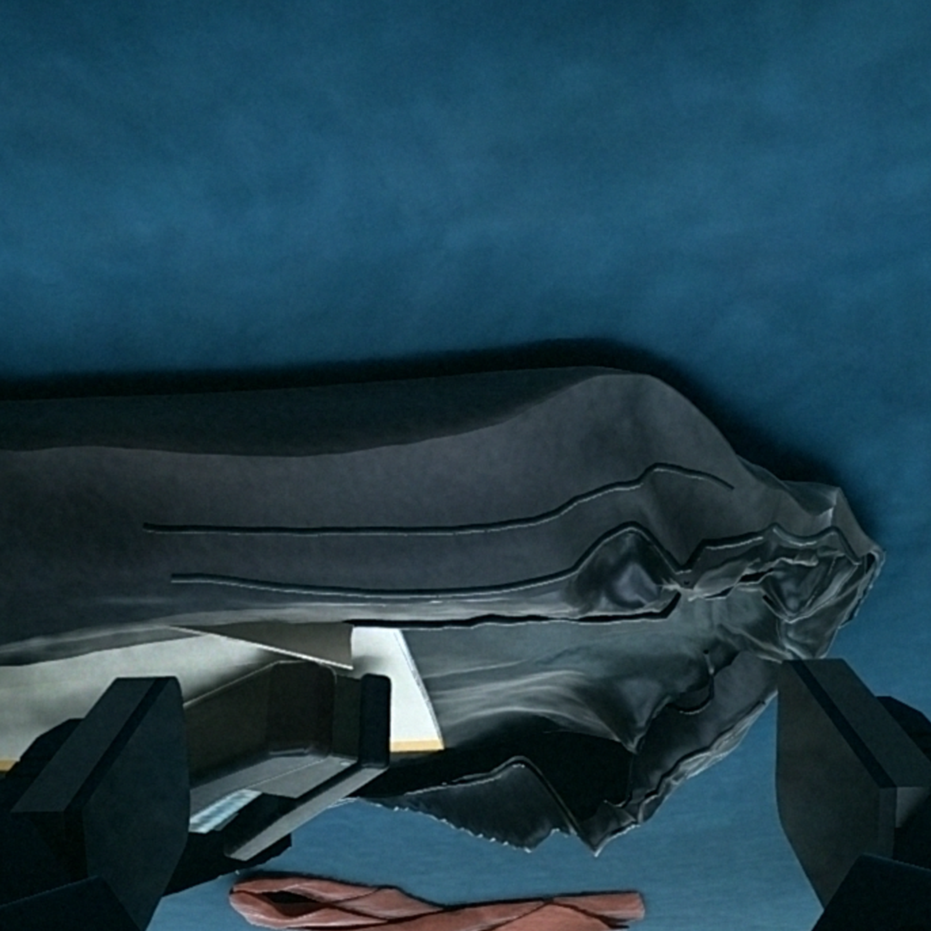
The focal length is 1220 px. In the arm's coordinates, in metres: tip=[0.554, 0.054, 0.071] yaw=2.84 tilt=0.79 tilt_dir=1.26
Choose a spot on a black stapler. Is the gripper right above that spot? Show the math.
Black stapler: at (273, 722)
Spot straight below the gripper: (474, 121)
Offset right in the picture: about -0.057 m
Offset up in the picture: about -0.171 m
Picture right, in the arm's axes = (cos(yaw), sin(yaw)) = (cos(2.84), sin(2.84)) = (-0.955, 0.297)
Picture up, in the arm's axes = (-sin(yaw), cos(yaw)) = (-0.297, -0.955)
Move = offset right * picture right + offset up * picture up = -0.057 * (-0.955, 0.297) + (-0.171) * (-0.297, -0.955) = (0.105, 0.146) m
Goal = tip + move = (0.554, 0.054) + (0.105, 0.146) = (0.659, 0.200) m
Length of the move = sqrt(0.105^2 + 0.146^2) = 0.180 m
Lined up (within 0.02 m)? 0.180 >= 0.02, so no
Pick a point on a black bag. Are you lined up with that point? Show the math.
Black bag: at (540, 501)
Spot straight below the gripper: (474, 121)
Offset right in the picture: about 0.013 m
Offset up in the picture: about -0.076 m
Picture right, in the arm's axes = (cos(yaw), sin(yaw)) = (cos(2.84), sin(2.84)) = (-0.955, 0.297)
Picture up, in the arm's axes = (-sin(yaw), cos(yaw)) = (-0.297, -0.955)
Move = offset right * picture right + offset up * picture up = 0.013 * (-0.955, 0.297) + (-0.076) * (-0.297, -0.955) = (0.010, 0.076) m
Goal = tip + move = (0.554, 0.054) + (0.010, 0.076) = (0.564, 0.130) m
Length of the move = sqrt(0.010^2 + 0.076^2) = 0.077 m
Lined up (within 0.02 m)? 0.077 >= 0.02, so no
